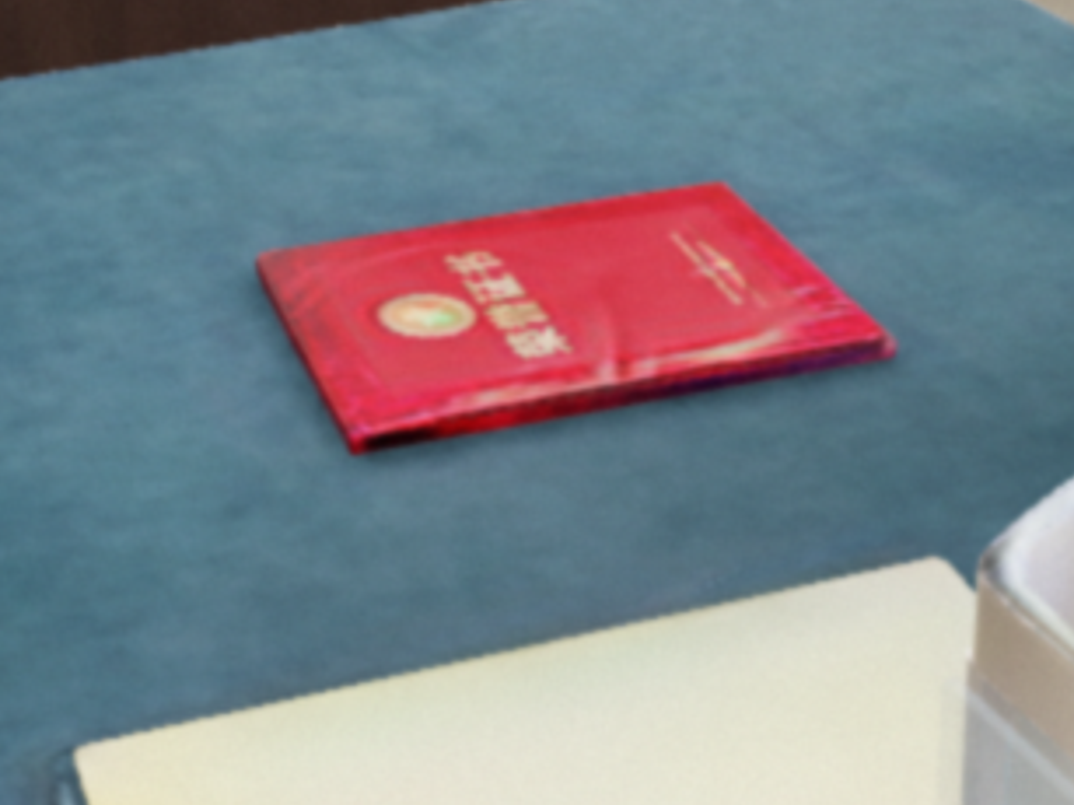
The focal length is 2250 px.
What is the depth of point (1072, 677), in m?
0.381
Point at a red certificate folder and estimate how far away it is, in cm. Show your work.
Position in the image: (543, 281)
Opposite edges: (297, 355), (811, 265)
Size in the image = sqrt((811 - 297)^2 + (355 - 265)^2) = 522 px
Physical size ≈ 21.7 cm
Distance = focal length * physical size / size in the image = 2250 * 21.7 / 522 = 93.5 cm
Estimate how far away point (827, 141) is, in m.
1.057
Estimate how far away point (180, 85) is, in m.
1.111
